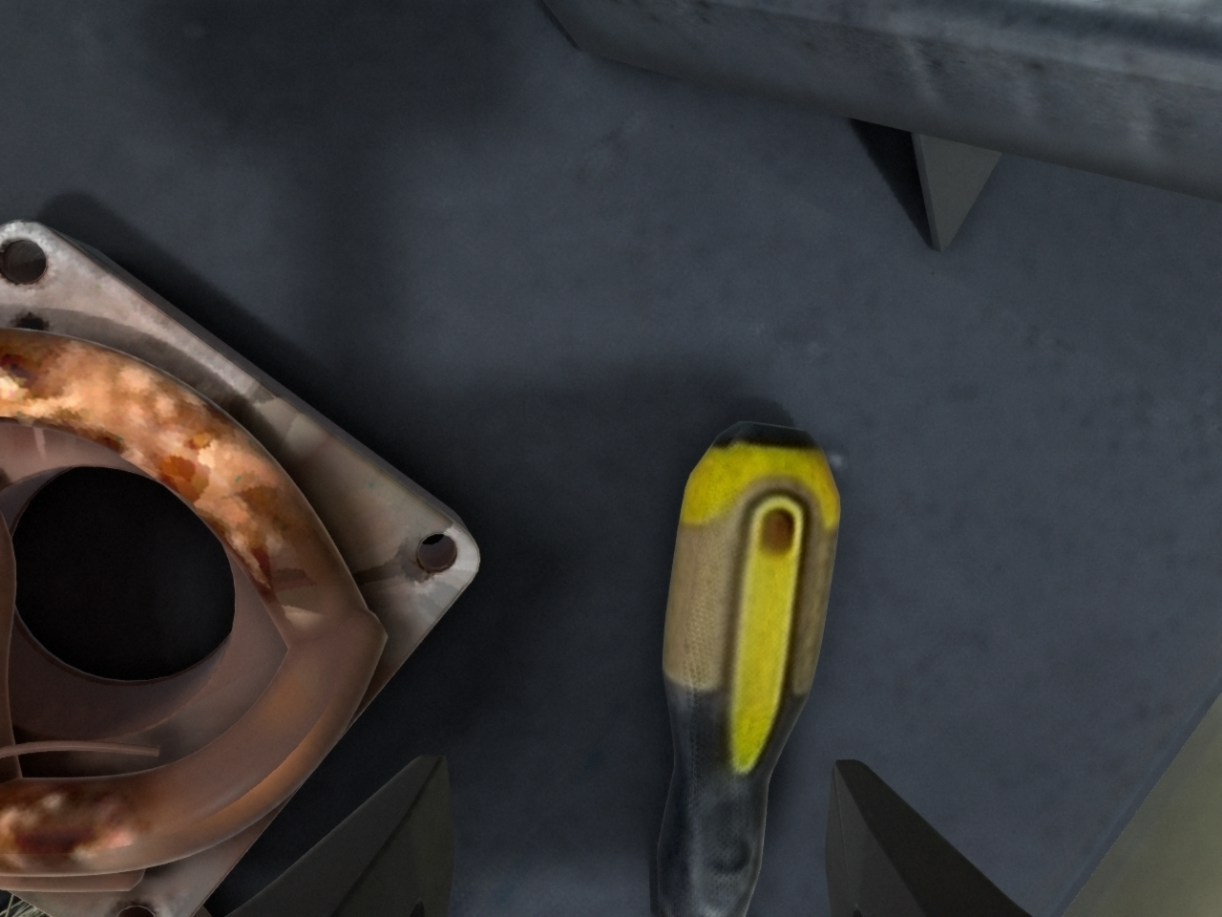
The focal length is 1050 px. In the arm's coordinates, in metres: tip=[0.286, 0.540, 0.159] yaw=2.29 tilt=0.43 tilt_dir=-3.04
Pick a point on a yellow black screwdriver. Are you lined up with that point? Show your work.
Yellow black screwdriver: at (744, 650)
Going straight down, the gripper lands at: (530, 630)
Error right in the image ≈ 0.031 m
Error up in the image ≈ 0.002 m
Image right, in the arm's axes = (cos(yaw), sin(yaw)) = (cos(2.29), sin(2.29)) = (-0.659, 0.752)
Image up, in the arm's axes = (-sin(yaw), cos(yaw)) = (-0.752, -0.659)
Move = error right * image right + error up * image up = 0.031 * (-0.659, 0.752) + 0.002 * (-0.752, -0.659) = (-0.022, 0.022) m
Goal = tip + move = (0.286, 0.540) + (-0.022, 0.022) = (0.264, 0.562) m
Length of the move = sqrt((-0.022)^2 + 0.022^2) = 0.031 m
Lined up (within 0.02 m)? 0.031 >= 0.02, so no
